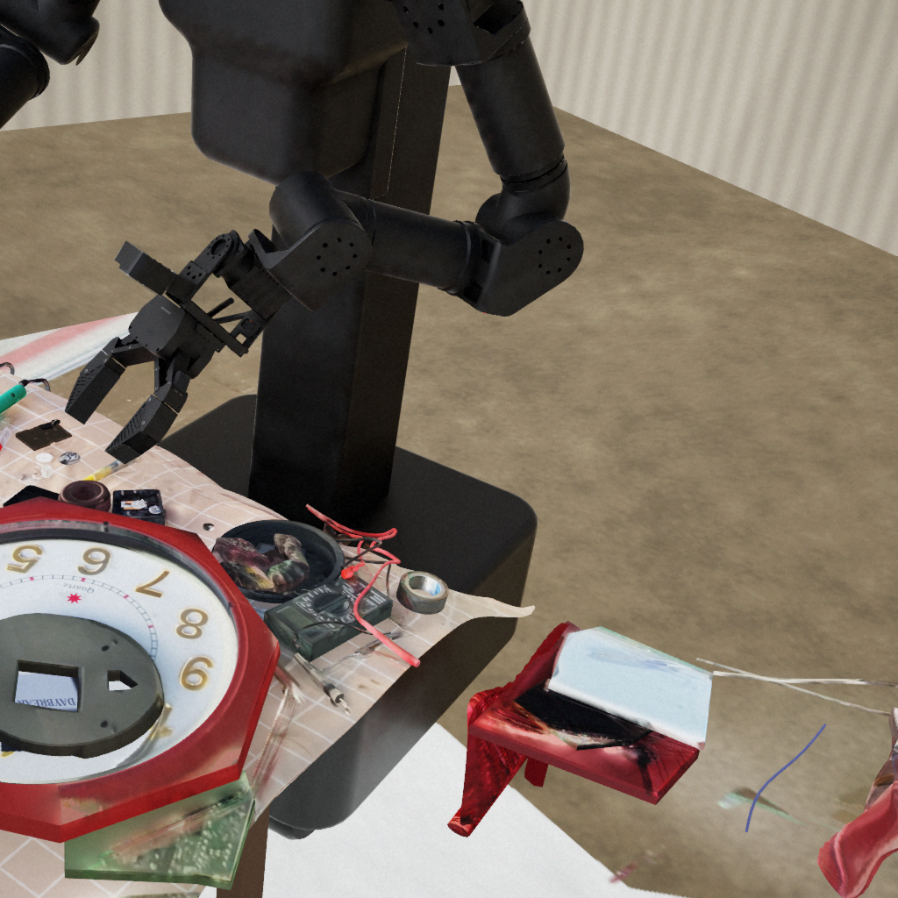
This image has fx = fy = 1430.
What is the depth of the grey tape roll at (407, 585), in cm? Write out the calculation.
Real size ≈ 5.7 cm
Edge pixels: (398, 585), (446, 600)
Size in pixels = √((446 − 398)² + (600 − 585)²) = 50 px
Distance from the camera = focal length × real size ÷ size in pixels = 1430 × 5.7 ÷ 50 = 163.0 cm
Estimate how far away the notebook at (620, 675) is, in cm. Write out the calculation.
Real size ≈ 20.7 cm
Edge pixels: (561, 652), (708, 711)
Size in pixels = √((708 − 561)² + (711 − 652)²) = 158 px
Distance from the camera = focal length × real size ÷ size in pixels = 1430 × 20.7 ÷ 158 = 187.3 cm
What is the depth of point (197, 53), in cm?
161.9
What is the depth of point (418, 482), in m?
2.242
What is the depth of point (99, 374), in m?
1.526
